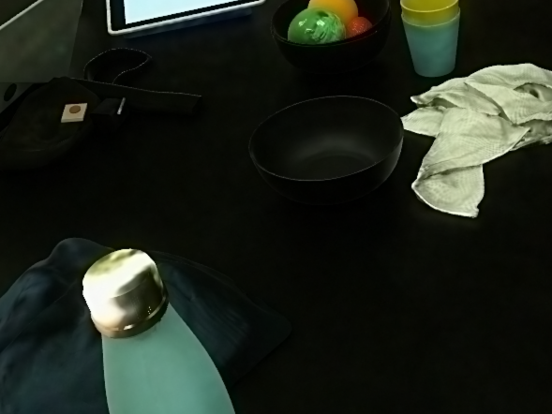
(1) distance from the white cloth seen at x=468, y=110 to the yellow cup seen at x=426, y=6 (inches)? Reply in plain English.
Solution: roughly 8.3 in
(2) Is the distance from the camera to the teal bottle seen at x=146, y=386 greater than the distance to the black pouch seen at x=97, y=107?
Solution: No
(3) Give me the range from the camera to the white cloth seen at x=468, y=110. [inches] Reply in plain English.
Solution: Maybe 35.7 in.
